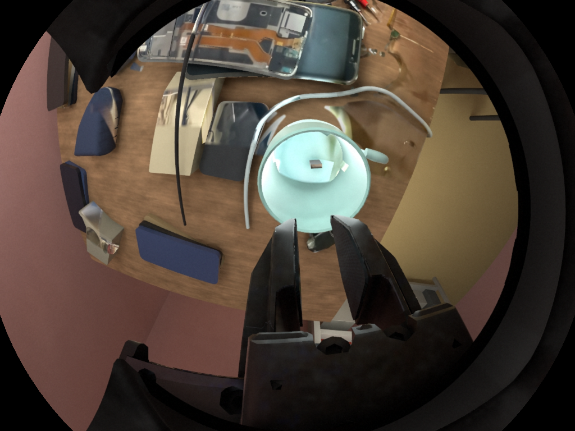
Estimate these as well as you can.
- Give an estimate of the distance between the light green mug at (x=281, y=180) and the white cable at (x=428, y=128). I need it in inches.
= 7.2
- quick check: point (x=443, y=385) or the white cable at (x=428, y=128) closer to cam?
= point (x=443, y=385)
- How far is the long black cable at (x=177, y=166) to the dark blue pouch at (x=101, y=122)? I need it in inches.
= 5.5
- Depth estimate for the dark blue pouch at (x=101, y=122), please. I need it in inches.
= 6.4
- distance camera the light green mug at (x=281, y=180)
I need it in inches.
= 8.7
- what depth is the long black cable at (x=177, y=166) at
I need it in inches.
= 6.8
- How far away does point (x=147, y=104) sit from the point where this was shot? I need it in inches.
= 7.6
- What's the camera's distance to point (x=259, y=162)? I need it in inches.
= 9.1
